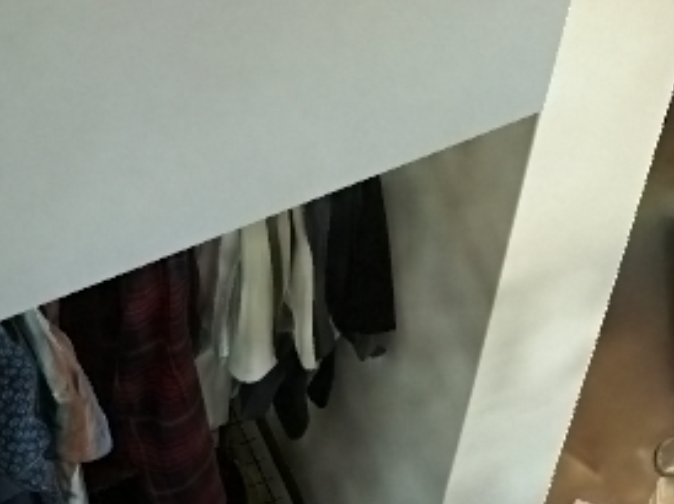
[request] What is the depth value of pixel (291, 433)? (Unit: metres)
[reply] 4.37 m.
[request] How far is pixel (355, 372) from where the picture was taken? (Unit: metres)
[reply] 4.18 m.
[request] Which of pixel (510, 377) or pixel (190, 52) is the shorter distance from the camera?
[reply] Pixel (190, 52).
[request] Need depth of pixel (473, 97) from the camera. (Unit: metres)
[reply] 3.13 m.
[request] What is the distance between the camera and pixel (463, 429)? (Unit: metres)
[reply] 3.85 m.
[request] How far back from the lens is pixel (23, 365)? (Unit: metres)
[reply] 3.74 m.
